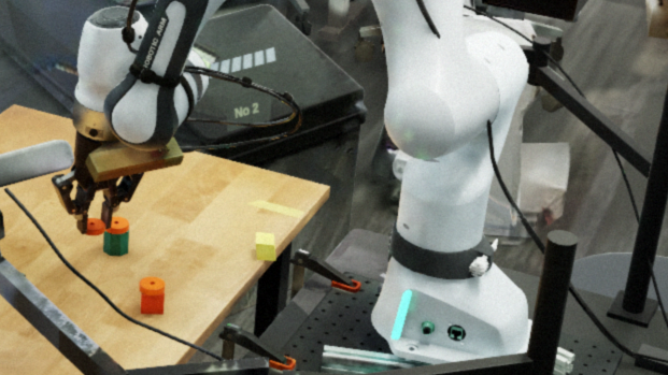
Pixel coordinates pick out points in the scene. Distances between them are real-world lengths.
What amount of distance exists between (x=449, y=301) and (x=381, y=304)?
0.11 meters

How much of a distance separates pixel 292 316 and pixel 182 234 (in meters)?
0.37

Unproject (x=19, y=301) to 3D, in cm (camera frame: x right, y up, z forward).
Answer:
(-31.8, -11.6, 168.1)

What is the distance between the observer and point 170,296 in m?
2.41

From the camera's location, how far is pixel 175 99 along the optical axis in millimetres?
2164

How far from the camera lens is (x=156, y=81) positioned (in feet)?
6.97

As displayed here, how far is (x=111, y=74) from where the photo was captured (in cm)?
223.4

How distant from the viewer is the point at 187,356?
2.29 meters

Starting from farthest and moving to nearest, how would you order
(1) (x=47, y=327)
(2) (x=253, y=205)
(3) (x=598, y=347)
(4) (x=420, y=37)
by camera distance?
1. (2) (x=253, y=205)
2. (3) (x=598, y=347)
3. (4) (x=420, y=37)
4. (1) (x=47, y=327)

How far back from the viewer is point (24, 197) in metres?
2.62

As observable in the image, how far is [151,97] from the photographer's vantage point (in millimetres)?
2137

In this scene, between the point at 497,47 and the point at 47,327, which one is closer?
the point at 47,327

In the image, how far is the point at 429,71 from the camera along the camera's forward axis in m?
1.93

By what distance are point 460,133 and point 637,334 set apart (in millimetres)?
529

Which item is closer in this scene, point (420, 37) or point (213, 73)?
point (420, 37)

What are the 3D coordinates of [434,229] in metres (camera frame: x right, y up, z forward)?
(0.124, -0.052, 2.054)

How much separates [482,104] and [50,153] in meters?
0.54
